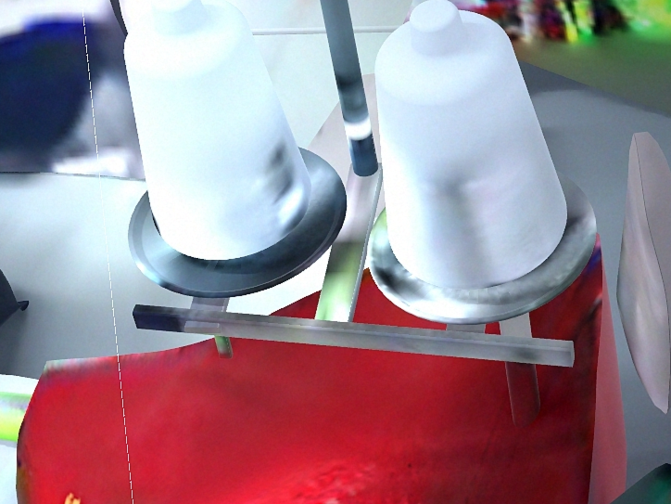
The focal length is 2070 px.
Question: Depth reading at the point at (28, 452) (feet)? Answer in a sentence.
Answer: By my estimate, the point at (28, 452) is 4.2 feet from the camera.

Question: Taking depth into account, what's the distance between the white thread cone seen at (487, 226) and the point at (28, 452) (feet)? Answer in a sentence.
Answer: The direct distance between the white thread cone seen at (487, 226) and the point at (28, 452) works out to 1.1 feet.

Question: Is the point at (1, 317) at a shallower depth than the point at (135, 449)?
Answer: no

